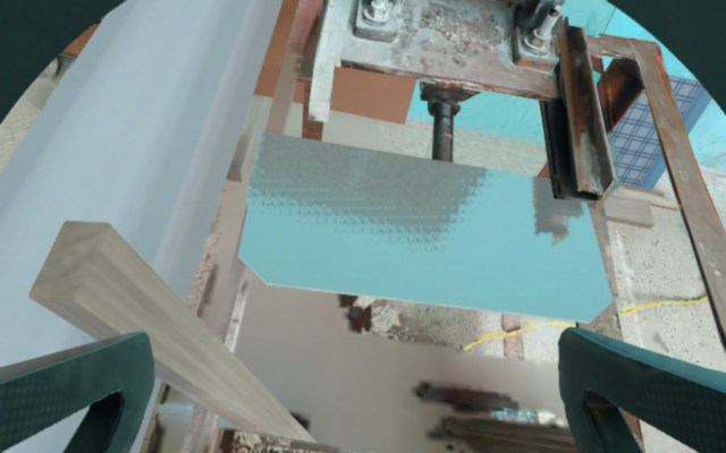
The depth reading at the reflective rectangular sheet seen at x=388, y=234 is 48 cm.
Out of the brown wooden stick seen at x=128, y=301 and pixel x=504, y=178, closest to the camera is the brown wooden stick seen at x=128, y=301.
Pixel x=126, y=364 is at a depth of 10 cm.
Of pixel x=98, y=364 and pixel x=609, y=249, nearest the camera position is pixel x=98, y=364.
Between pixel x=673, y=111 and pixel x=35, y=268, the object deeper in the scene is pixel x=673, y=111.
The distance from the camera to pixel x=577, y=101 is 59 cm.
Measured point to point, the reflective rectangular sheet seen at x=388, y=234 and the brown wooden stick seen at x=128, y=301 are 30 cm apart.
